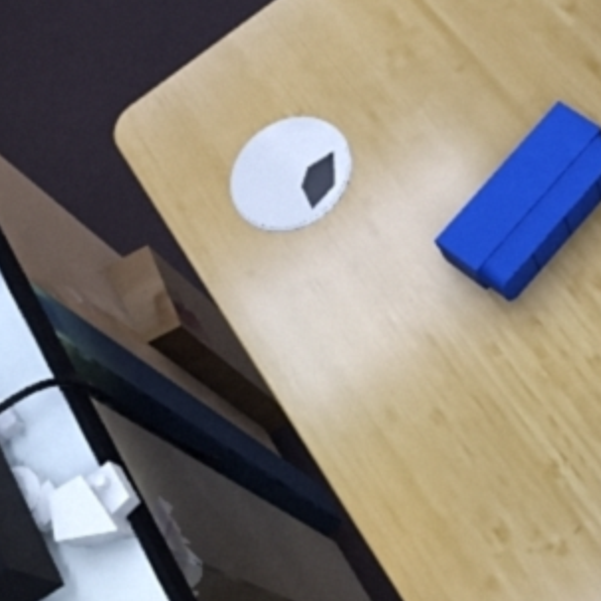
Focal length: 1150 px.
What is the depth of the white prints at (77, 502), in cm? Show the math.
True size ≈ 4.3 cm
Opposite edges: (76, 478), (79, 547)
Size in the image = √((79 − 76)² + (547 − 478)²) = 69 px
Depth = focal length × true size ÷ size in the image = 1150 × 4.3 ÷ 69 = 71.7 cm
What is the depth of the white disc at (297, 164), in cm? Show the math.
True size ≈ 8.8 cm
Opposite edges: (247, 216), (332, 130)
Size in the image = √((332 − 247)² + (216 − 130)²) = 121 px
Depth = focal length × true size ÷ size in the image = 1150 × 8.8 ÷ 121 = 83.6 cm
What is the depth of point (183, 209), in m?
0.851
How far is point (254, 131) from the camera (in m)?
0.859
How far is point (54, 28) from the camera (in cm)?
204.2
